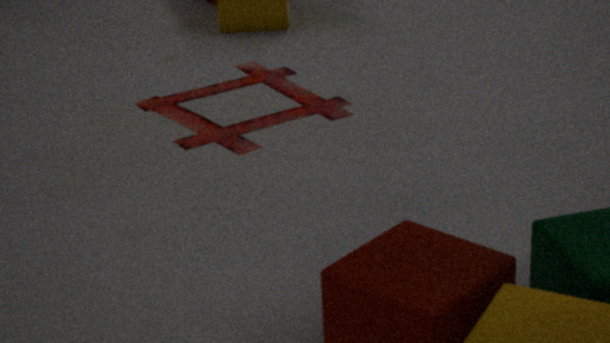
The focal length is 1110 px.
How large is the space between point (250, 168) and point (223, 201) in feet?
0.13

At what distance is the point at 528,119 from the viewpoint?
0.63m

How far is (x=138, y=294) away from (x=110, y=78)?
285 mm

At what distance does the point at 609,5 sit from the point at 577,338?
527mm

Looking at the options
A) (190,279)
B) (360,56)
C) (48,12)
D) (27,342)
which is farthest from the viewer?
(48,12)

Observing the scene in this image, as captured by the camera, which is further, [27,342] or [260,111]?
[260,111]

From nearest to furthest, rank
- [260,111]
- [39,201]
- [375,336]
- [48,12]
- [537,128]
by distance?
[375,336] < [39,201] < [537,128] < [260,111] < [48,12]

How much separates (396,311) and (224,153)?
0.850 ft

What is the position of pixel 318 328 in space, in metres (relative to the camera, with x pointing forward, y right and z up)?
(0.446, 0.005, -0.063)

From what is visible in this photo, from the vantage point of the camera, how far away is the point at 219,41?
79.1 centimetres

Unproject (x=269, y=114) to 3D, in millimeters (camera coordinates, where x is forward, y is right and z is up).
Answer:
(656, -21, 33)

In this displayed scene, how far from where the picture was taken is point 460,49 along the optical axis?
2.449 ft

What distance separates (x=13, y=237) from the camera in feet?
1.74

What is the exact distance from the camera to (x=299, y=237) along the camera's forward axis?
516 millimetres

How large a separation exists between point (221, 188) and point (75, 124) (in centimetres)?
13.5

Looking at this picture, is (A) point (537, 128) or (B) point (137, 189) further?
(A) point (537, 128)

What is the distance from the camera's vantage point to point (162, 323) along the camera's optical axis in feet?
1.49

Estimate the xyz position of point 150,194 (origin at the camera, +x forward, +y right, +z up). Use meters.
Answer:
(0.567, -0.078, -0.012)

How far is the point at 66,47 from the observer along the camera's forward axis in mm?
797

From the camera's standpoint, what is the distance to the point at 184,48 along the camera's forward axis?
0.78 metres

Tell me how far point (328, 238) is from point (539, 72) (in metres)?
0.25

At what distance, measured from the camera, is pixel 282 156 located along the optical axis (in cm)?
60.1

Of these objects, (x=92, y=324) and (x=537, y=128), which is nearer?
(x=92, y=324)
